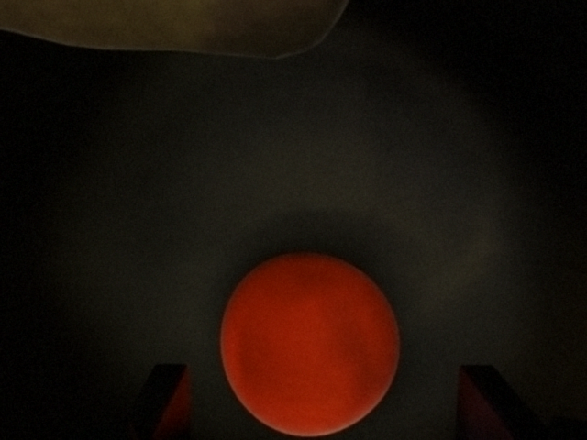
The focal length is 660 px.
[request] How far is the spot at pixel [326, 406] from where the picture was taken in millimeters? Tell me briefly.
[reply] It's about 145 mm away.
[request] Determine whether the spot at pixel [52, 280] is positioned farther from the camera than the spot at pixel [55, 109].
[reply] Yes.
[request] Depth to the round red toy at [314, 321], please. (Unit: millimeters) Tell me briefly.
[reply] It's about 150 mm away.
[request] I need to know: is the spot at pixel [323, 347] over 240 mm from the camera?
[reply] No.
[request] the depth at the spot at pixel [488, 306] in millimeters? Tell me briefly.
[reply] Estimated at 177 mm.
